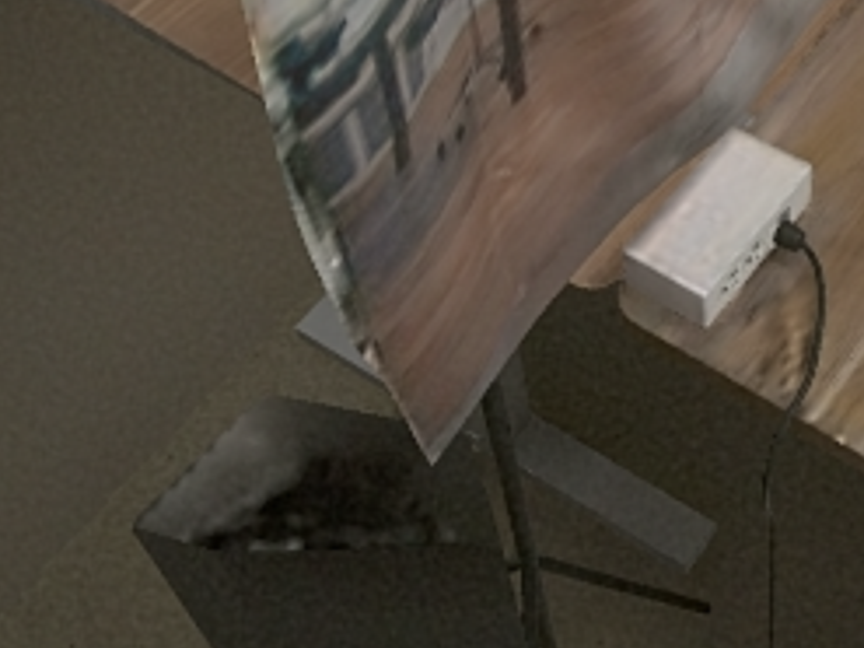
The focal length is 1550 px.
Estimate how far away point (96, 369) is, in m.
2.133
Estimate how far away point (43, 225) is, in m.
2.287
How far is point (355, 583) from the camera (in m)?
1.206
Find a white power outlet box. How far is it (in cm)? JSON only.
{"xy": [753, 197], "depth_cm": 110.5}
